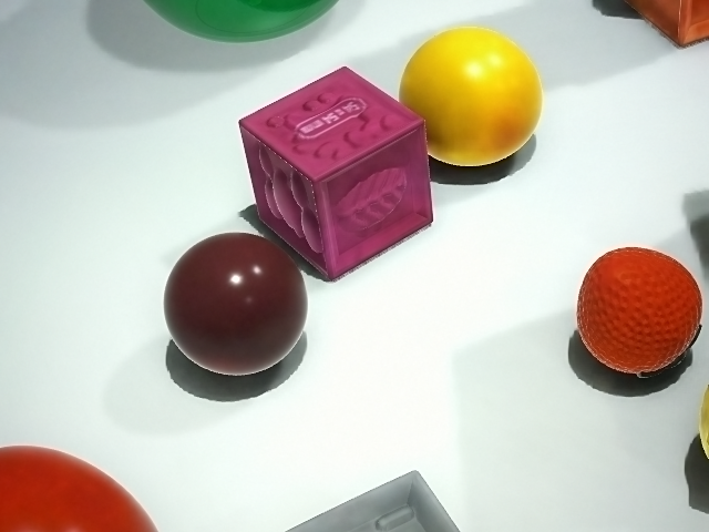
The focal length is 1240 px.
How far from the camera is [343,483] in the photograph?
0.424m

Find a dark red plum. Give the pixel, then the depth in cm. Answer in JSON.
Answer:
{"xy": [242, 324], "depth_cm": 43.3}

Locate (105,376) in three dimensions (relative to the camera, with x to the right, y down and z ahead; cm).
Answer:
(-9.5, 4.2, 47.3)

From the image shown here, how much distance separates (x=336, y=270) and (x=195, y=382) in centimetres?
7.4

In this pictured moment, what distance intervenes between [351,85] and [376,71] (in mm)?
101

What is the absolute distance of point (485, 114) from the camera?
0.508m

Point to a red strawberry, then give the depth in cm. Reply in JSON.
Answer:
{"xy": [661, 303], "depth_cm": 41.6}

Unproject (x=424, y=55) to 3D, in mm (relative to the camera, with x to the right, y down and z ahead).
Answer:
(30, -88, 521)

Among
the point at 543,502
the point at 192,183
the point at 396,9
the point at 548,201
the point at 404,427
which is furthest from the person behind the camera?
the point at 396,9

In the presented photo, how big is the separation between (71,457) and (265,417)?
99 mm

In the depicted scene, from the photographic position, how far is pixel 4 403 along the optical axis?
469 mm

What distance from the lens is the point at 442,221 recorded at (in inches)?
20.41

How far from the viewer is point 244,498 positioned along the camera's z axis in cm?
42.4

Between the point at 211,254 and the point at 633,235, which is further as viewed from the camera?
the point at 633,235

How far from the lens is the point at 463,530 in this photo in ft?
1.328

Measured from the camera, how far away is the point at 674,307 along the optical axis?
16.46 inches

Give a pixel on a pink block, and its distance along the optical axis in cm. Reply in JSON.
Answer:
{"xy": [352, 167], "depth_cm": 47.6}

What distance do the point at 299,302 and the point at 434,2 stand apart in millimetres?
257

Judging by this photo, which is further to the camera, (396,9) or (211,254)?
(396,9)

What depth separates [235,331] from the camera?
433 mm

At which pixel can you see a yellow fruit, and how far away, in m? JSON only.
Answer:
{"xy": [484, 111], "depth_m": 0.508}
